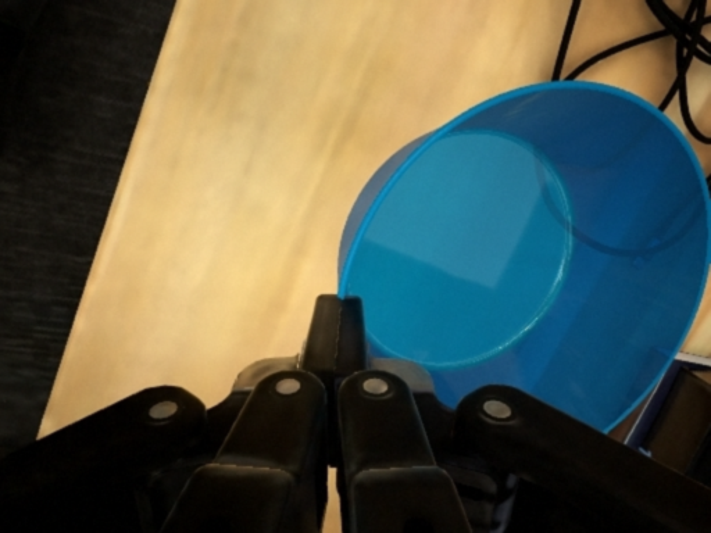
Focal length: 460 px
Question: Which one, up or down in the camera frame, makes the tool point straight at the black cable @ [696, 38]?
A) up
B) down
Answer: A

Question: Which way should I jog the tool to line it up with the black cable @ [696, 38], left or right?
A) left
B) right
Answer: B

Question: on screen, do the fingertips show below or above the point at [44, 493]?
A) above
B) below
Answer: A

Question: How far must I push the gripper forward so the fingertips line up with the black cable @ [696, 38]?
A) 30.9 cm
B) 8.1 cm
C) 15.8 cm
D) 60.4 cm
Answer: C

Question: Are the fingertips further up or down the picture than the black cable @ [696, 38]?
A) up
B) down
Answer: B

